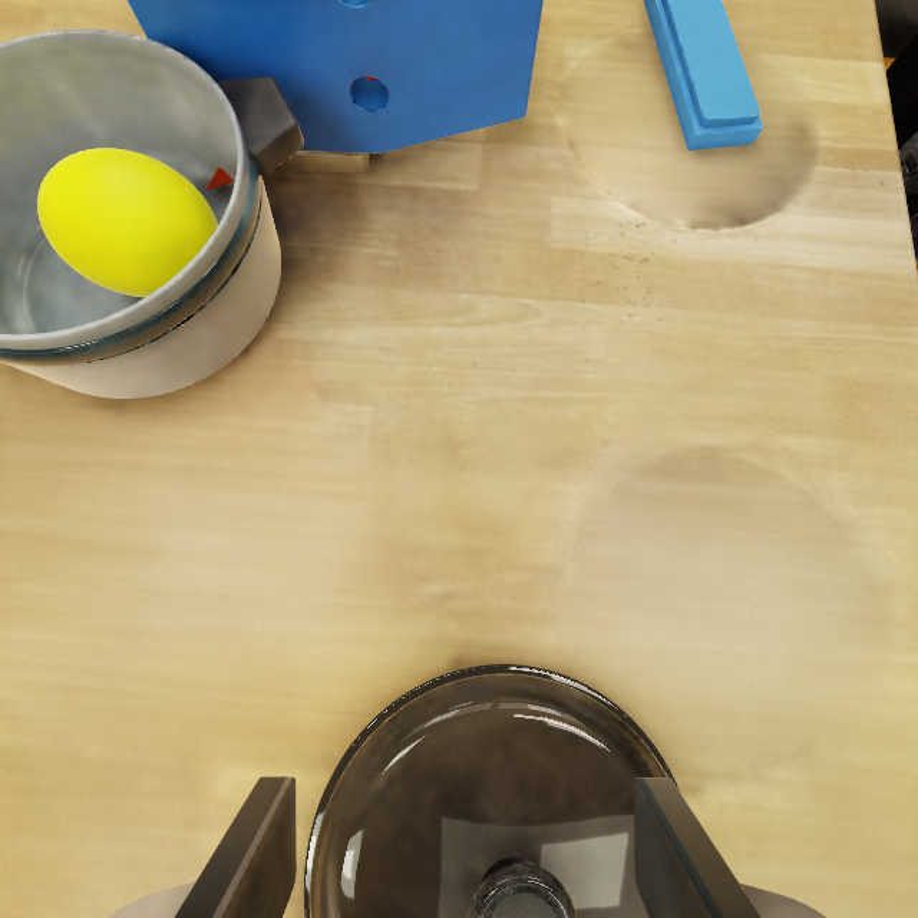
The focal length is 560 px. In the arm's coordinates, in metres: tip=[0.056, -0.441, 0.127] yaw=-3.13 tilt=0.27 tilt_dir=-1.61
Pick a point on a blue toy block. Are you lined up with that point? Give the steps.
Blue toy block: at (710, 66)
Where the gripper would land: (460, 745)
Offset right in the image ~ 0.116 m
Offset up in the image ~ 0.283 m
Image right, in the arm's axes = (cos(yaw), sin(yaw)) = (cos(-3.13), sin(-3.13)) = (-1.000, -0.012)
Image up, in the arm's axes = (-sin(yaw), cos(yaw)) = (0.012, -1.000)
Move = offset right * image right + offset up * image up = 0.116 * (-1.000, -0.012) + 0.283 * (0.012, -1.000) = (-0.113, -0.284) m
Goal = tip + move = (0.056, -0.441) + (-0.113, -0.284) = (-0.057, -0.725) m
Distance to move = sqrt((-0.113)**2 + (-0.284)**2) = 0.306 m
Lined up (within 0.02 m)? 0.306 >= 0.02, so no
